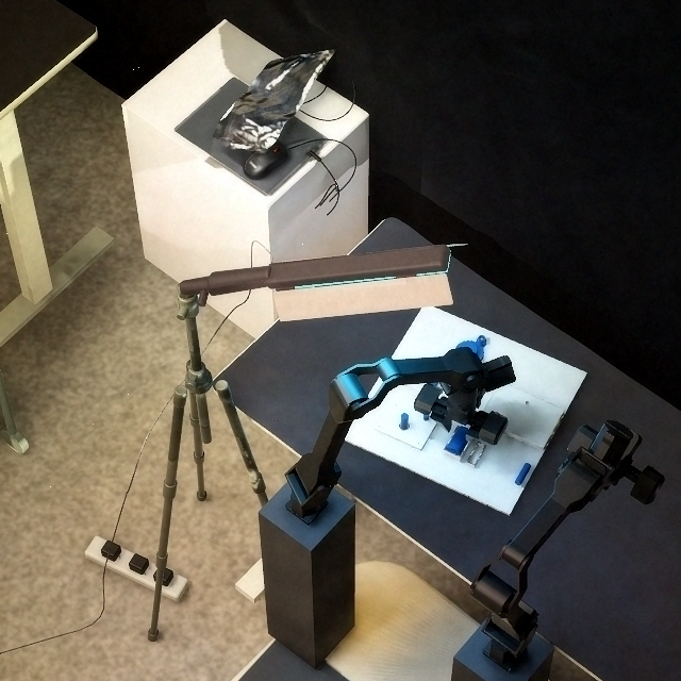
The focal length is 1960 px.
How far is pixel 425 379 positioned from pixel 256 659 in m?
1.009

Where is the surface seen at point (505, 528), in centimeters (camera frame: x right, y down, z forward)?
(33.3, 37.8, 393.5)

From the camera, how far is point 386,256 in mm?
3473

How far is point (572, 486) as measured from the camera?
11.367ft

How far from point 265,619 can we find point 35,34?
151.6 centimetres

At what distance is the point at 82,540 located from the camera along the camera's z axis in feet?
16.104

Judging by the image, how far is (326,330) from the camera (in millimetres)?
4202

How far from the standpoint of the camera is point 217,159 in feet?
15.568

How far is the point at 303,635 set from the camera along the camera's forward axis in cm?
428.7

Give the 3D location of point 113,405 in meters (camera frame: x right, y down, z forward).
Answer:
(-0.595, 0.171, 5.126)

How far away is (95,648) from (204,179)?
46.25 inches

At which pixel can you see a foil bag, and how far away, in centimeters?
(292, 75), 474.6 centimeters

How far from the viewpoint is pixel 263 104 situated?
15.586ft

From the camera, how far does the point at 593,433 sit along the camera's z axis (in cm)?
364.6

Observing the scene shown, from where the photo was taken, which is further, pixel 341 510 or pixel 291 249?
pixel 291 249

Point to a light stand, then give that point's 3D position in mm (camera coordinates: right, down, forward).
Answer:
(321, 273), at (-34, -120, 3529)

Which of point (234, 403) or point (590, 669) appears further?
point (234, 403)

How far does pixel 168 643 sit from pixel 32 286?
1.067 metres

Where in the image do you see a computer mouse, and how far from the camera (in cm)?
(259, 167), 470.1 cm

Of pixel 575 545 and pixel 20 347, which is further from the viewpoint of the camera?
pixel 20 347
